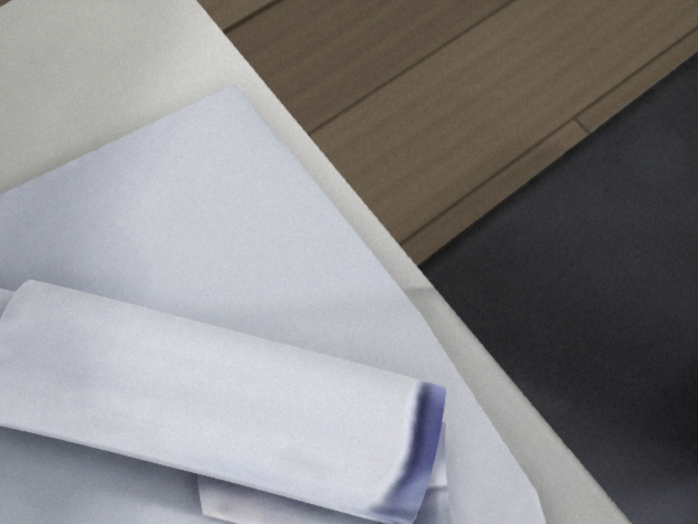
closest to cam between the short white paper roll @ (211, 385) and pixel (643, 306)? short white paper roll @ (211, 385)
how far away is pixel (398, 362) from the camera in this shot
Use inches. 14.9
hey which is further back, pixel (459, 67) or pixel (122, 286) pixel (459, 67)
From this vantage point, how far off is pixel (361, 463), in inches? 12.3
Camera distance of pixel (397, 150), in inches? 52.9
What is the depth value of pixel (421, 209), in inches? 51.8
